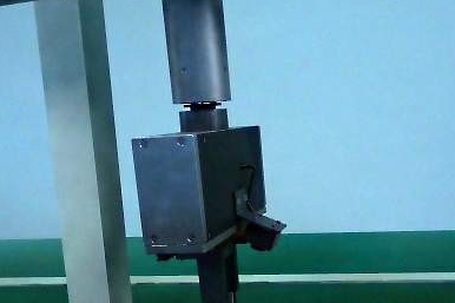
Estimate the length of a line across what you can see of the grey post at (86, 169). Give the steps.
True size ~ 5.4 cm
Edges: (54, 173), (118, 167)
Size in pixels = sqrt((118 - 54)**2 + (173 - 167)**2) = 64 px
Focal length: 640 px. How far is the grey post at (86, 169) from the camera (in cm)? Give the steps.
Distance = focal length * true size / size in pixels = 640 * 5.4 / 64 = 54.0 cm
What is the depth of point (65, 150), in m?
0.519
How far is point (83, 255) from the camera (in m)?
0.536
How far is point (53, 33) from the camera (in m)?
0.500
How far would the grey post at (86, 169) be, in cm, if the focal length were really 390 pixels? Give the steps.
Distance = focal length * true size / size in pixels = 390 * 5.4 / 64 = 32.9 cm
